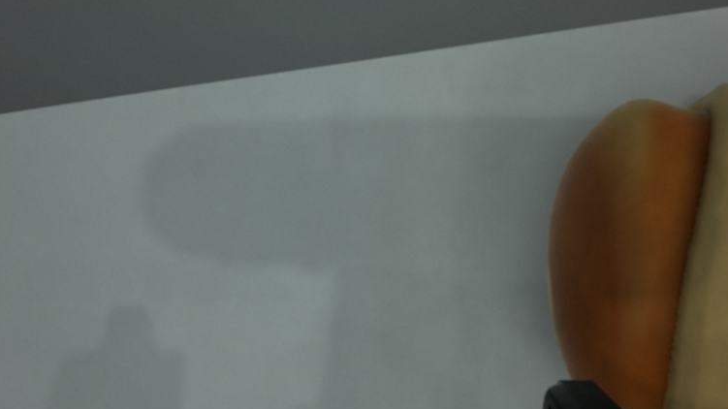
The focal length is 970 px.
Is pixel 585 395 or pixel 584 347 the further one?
pixel 584 347

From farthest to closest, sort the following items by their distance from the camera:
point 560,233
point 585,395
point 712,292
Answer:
1. point 560,233
2. point 712,292
3. point 585,395

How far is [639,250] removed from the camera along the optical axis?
149mm

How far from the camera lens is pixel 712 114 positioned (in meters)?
0.160

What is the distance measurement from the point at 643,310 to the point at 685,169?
23 millimetres

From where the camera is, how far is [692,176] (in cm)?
15.1

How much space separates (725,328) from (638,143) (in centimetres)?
3.2

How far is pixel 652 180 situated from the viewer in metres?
0.151

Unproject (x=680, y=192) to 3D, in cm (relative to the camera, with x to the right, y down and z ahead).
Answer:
(4.8, -0.2, 15.0)

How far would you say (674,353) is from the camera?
0.482ft

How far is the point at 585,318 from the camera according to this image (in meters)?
0.156

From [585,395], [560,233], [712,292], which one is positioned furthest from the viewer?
[560,233]

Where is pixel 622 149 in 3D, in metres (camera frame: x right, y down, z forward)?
(0.041, -0.009, 0.156)

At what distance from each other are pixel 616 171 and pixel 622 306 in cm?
2.1

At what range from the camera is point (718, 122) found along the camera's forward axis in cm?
15.5

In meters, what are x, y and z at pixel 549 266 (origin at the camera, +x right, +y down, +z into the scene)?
(0.032, 0.011, 0.171)

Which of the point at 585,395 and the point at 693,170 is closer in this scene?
the point at 585,395

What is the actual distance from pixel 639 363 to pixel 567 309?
0.051ft

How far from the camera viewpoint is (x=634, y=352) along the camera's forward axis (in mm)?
150

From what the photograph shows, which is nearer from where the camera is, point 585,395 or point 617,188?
point 585,395

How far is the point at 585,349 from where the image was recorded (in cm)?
15.7

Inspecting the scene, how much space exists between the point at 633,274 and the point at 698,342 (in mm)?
14
